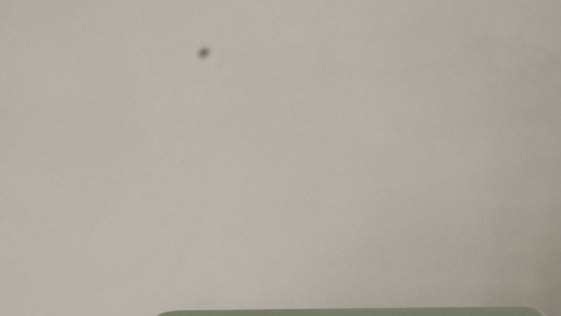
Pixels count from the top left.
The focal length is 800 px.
What's the 3D distance the point at (138,193) to the point at (166,315)? -> approximately 90 millimeters
Tell me whether the point at (166,315) is closer to the camera than the point at (265,271). -> yes
depth of the point at (265,282) -> approximately 173 millimeters
